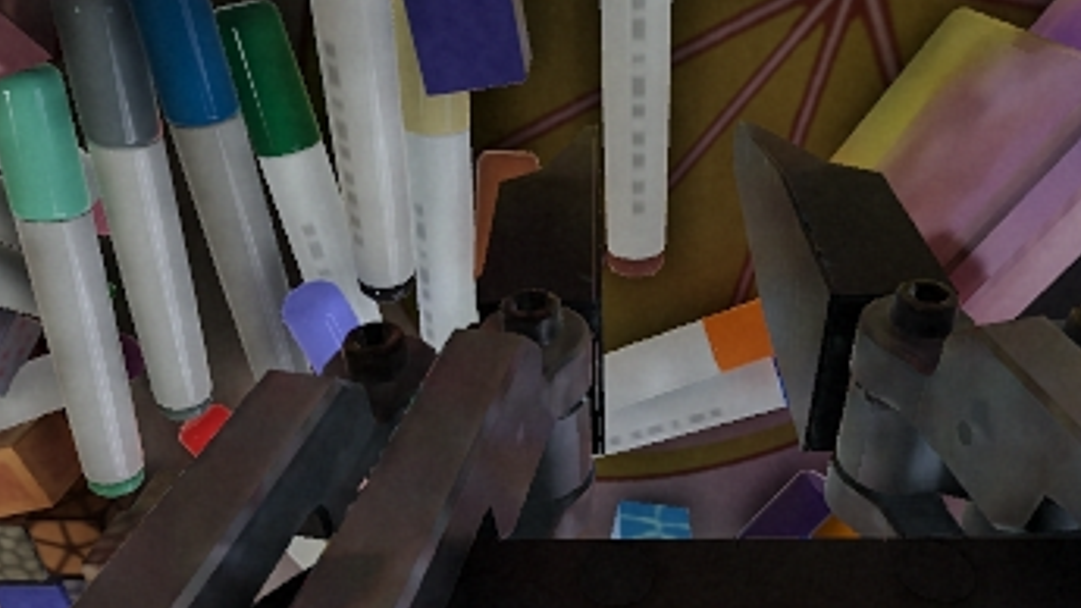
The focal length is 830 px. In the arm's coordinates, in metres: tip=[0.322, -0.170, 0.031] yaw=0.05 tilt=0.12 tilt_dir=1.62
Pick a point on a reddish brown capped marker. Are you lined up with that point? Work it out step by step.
Reddish brown capped marker: pixel (640, 224)
Where the gripper would land: (651, 84)
Gap right in the picture ≈ -0.001 m
Gap up in the picture ≈ -0.030 m
Picture right, in the arm's axes = (cos(yaw), sin(yaw)) = (cos(0.05), sin(0.05)) = (0.999, 0.050)
Picture up, in the arm's axes = (-sin(yaw), cos(yaw)) = (-0.050, 0.999)
Move = gap right * picture right + gap up * picture up = -0.001 * (0.999, 0.050) + (-0.030) * (-0.050, 0.999) = (0.001, -0.030) m
Target = tip + move = (0.322, -0.170) + (0.001, -0.030) = (0.323, -0.200) m
Length of the move = sqrt(0.001^2 + (-0.030)^2) = 0.030 m
Lined up (within 0.02 m)? 0.030 >= 0.02, so no
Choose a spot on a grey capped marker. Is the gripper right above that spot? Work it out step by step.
Grey capped marker: pixel (133, 177)
Where the gripper would land: (651, 84)
Gap right in the picture ≈ -0.104 m
Gap up in the picture ≈ -0.014 m
Picture right, in the arm's axes = (cos(yaw), sin(yaw)) = (cos(0.05), sin(0.05)) = (0.999, 0.050)
Picture up, in the arm's axes = (-sin(yaw), cos(yaw)) = (-0.050, 0.999)
Move = gap right * picture right + gap up * picture up = -0.104 * (0.999, 0.050) + (-0.014) * (-0.050, 0.999) = (-0.103, -0.019) m
Target = tip + move = (0.322, -0.170) + (-0.103, -0.019) = (0.219, -0.189) m
Length of the move = sqrt((-0.103)^2 + (-0.019)^2) = 0.105 m
Lined up (within 0.02 m)? 0.105 >= 0.02, so no
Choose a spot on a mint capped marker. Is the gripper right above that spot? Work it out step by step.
Mint capped marker: pixel (98, 418)
Where the gripper would land: (651, 84)
Gap right in the picture ≈ -0.128 m
Gap up in the picture ≈ -0.071 m
Picture right, in the arm's axes = (cos(yaw), sin(yaw)) = (cos(0.05), sin(0.05)) = (0.999, 0.050)
Picture up, in the arm's axes = (-sin(yaw), cos(yaw)) = (-0.050, 0.999)
Move = gap right * picture right + gap up * picture up = -0.128 * (0.999, 0.050) + (-0.071) * (-0.050, 0.999) = (-0.124, -0.077) m
Target = tip + move = (0.322, -0.170) + (-0.124, -0.077) = (0.198, -0.247) m
Length of the move = sqrt((-0.124)^2 + (-0.077)^2) = 0.146 m
Lined up (within 0.02 m)? 0.146 >= 0.02, so no
